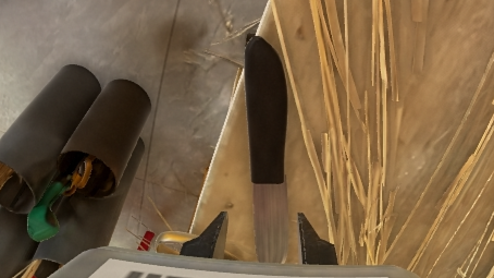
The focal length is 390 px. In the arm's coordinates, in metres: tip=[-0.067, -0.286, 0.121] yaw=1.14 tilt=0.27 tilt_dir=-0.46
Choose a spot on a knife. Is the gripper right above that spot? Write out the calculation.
Knife: pixel (261, 99)
Spot straight below the gripper: (266, 137)
Gap right in the image ≈ -0.002 m
Gap up in the image ≈ 0.026 m
Image right, in the arm's axes = (cos(yaw), sin(yaw)) = (cos(1.14), sin(1.14)) = (0.418, 0.909)
Image up, in the arm's axes = (-sin(yaw), cos(yaw)) = (-0.909, 0.418)
Move = gap right * image right + gap up * image up = -0.002 * (0.418, 0.909) + 0.026 * (-0.909, 0.418) = (-0.024, 0.009) m
Target = tip + move = (-0.067, -0.286) + (-0.024, 0.009) = (-0.091, -0.277) m
Length of the move = sqrt((-0.024)^2 + 0.009^2) = 0.026 m
Lined up (within 0.02 m)? 0.026 >= 0.02, so no
